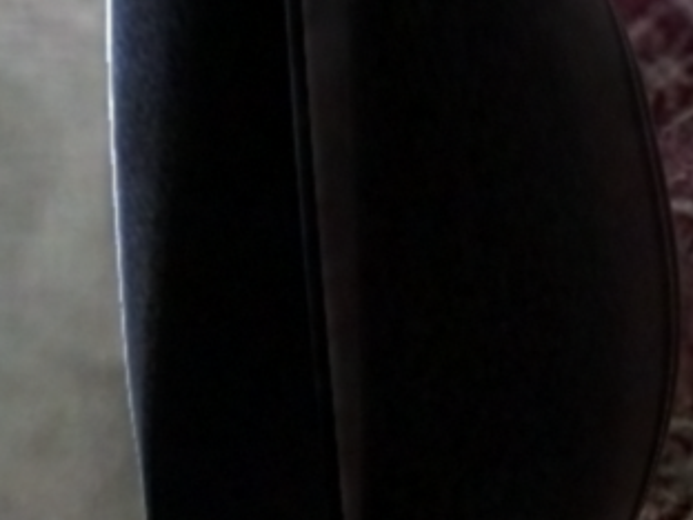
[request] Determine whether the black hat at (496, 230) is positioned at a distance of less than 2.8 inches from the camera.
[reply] No
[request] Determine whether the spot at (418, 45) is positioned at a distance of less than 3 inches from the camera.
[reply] No
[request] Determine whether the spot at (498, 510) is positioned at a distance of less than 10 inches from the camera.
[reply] Yes
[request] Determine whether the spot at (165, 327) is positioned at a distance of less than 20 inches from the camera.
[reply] Yes
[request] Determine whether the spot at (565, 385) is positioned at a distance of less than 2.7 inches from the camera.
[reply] No
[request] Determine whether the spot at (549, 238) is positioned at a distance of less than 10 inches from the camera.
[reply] Yes
